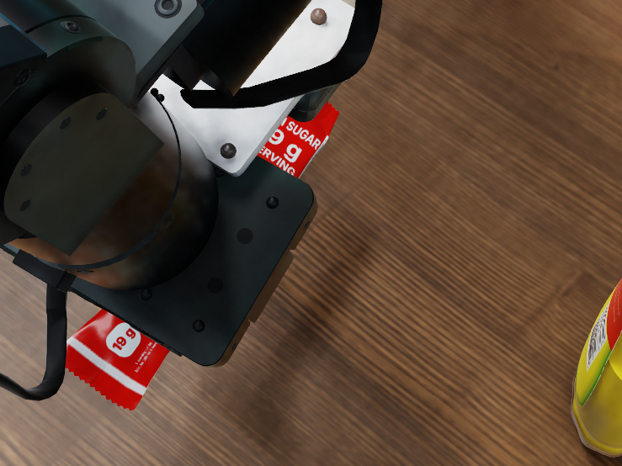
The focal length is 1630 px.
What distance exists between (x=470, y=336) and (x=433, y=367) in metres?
0.02

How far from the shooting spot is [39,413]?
0.66 metres

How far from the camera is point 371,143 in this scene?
729 mm

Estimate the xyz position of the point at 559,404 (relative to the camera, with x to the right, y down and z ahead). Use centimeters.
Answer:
(10.2, 7.0, 67.5)

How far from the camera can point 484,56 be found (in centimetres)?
75.5

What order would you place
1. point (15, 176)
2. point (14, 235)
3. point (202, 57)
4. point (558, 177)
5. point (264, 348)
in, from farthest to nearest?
point (558, 177) → point (264, 348) → point (202, 57) → point (14, 235) → point (15, 176)

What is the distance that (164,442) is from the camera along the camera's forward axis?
65.8 centimetres

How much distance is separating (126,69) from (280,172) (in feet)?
0.50

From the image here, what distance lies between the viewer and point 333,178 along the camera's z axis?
72.0 centimetres

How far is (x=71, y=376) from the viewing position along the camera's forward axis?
2.195 feet

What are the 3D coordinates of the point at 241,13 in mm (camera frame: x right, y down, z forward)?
(-18, -56, 415)

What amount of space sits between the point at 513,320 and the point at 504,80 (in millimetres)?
121

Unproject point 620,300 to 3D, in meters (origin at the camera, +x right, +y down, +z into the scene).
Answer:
(0.111, 0.024, 0.591)

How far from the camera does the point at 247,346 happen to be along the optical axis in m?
0.68

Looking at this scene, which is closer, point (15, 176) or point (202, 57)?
point (15, 176)

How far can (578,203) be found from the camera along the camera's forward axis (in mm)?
721

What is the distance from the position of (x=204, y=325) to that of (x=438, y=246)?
22.2 cm

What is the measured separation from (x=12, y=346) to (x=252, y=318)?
7.53 inches

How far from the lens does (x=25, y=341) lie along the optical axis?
2.215 ft

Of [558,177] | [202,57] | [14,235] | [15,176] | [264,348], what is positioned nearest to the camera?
[15,176]

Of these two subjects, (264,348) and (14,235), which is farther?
(264,348)

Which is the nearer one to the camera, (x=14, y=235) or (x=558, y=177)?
(x=14, y=235)

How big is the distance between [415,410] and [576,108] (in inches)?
6.60
